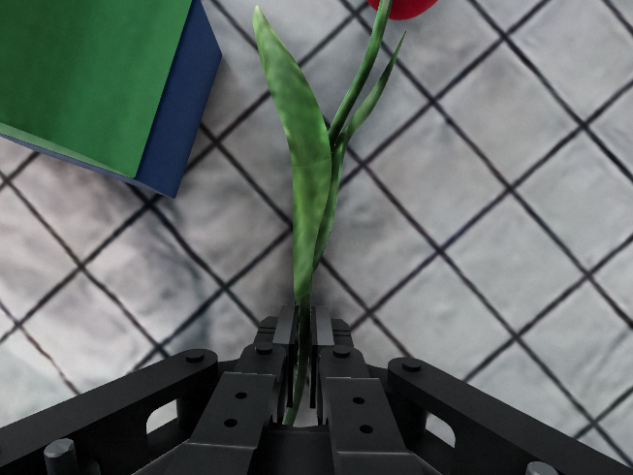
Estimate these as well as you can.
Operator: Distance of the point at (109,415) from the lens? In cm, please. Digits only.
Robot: 7.7
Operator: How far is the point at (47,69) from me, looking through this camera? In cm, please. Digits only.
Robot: 9.3
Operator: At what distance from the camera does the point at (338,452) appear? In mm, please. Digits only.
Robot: 63
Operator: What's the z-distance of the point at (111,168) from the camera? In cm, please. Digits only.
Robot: 11.3
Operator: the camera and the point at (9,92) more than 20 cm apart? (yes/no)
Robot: no
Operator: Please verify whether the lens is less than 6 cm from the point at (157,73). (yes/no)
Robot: no
